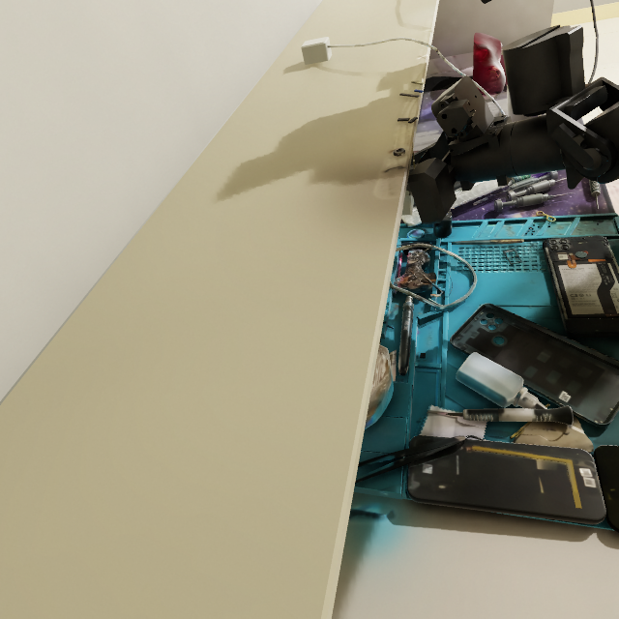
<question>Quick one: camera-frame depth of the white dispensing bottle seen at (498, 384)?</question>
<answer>17.5 inches from the camera.</answer>
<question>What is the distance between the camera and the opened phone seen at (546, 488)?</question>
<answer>Roughly 14.8 inches from the viewpoint.</answer>
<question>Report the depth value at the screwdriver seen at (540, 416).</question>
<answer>It's roughly 16.5 inches from the lens.</answer>
